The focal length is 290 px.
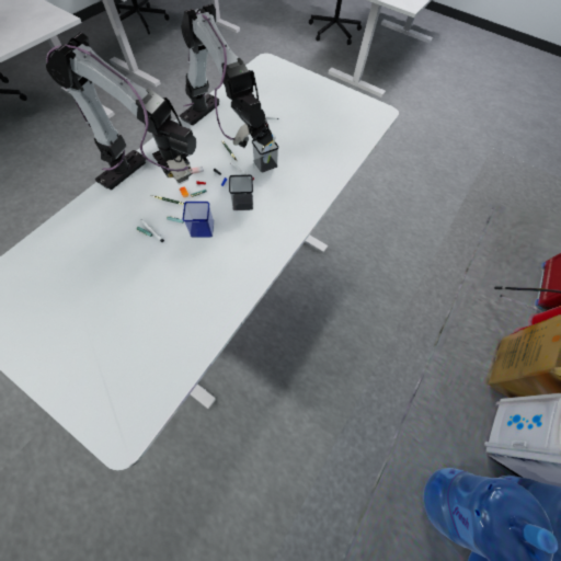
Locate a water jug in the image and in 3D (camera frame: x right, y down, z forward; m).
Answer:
(512,514), at (0.918, 0.927, 1.167)

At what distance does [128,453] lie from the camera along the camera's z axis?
762mm

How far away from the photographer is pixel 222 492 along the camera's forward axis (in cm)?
155.5

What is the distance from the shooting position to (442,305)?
6.799 feet

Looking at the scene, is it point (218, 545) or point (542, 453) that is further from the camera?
point (218, 545)

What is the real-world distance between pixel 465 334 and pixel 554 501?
93.1 centimetres

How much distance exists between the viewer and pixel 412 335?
196.7cm

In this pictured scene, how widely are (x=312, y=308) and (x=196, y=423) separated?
0.999 meters

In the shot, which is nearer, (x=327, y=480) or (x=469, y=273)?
(x=327, y=480)

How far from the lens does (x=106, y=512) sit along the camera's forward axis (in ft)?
4.917

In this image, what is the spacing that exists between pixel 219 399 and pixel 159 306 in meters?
1.025

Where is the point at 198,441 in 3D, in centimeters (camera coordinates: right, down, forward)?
(-45.8, 90.0, 165.1)

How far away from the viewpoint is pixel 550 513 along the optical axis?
4.094 feet

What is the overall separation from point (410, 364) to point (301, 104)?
162.8 cm

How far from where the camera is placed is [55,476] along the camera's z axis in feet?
5.099

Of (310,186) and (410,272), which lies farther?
(410,272)

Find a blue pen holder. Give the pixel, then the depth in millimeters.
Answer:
(204,227), 1000 millimeters

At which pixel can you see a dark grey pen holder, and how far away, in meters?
(244, 185), 1.104 meters

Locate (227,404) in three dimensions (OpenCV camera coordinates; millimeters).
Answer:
(-314, 734, 1737)

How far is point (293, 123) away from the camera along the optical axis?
133.3cm
